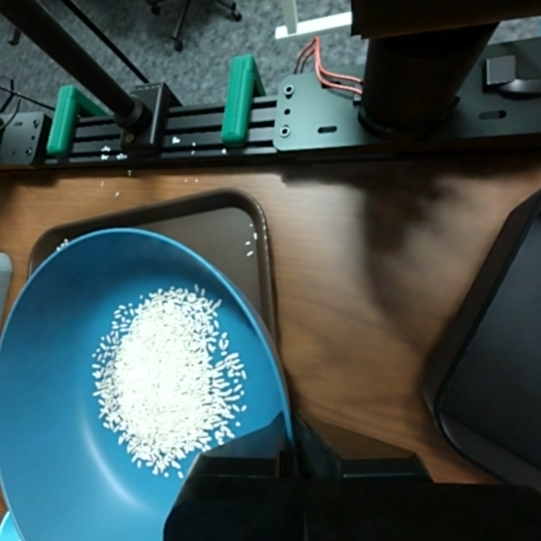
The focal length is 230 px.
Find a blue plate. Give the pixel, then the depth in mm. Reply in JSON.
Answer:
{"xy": [53, 474], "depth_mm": 159}

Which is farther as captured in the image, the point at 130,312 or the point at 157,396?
the point at 130,312

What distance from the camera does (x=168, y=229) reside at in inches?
9.66

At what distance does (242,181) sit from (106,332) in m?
0.182

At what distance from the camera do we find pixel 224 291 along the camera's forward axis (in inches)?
5.88

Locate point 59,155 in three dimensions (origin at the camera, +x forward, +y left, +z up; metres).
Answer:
(0.272, 0.250, 0.138)

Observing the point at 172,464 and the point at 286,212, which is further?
the point at 286,212

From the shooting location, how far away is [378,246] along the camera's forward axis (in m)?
0.190

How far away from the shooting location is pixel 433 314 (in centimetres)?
17.4

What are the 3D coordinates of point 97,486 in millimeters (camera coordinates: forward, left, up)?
(165, 121, -152)

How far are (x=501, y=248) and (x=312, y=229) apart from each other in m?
0.131

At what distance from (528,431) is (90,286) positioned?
319 millimetres

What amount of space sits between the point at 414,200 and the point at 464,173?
0.042 metres

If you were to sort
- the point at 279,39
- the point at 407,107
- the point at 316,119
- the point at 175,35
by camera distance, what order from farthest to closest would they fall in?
the point at 175,35
the point at 279,39
the point at 316,119
the point at 407,107

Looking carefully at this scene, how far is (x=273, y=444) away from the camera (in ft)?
0.207

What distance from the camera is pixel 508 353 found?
0.513 feet

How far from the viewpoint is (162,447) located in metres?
0.162

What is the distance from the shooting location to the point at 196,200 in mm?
226
